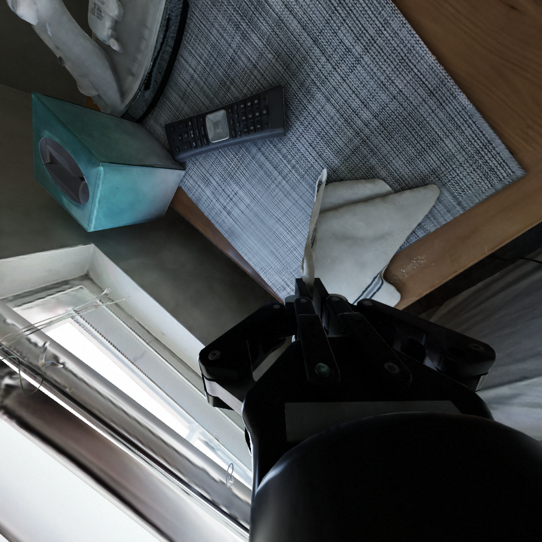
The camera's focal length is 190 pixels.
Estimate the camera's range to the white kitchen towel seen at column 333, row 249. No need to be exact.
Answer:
29 centimeters
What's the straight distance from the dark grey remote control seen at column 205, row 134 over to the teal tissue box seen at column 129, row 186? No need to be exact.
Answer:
13 centimeters
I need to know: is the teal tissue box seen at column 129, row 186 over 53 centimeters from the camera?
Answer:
no
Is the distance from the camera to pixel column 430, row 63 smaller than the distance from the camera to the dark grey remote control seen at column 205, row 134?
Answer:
yes
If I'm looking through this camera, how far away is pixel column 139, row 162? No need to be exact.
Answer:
26 centimeters
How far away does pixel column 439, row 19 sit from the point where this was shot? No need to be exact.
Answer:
19 centimeters
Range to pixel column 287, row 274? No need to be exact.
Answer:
33 centimeters
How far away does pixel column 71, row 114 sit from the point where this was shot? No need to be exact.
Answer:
23 centimeters
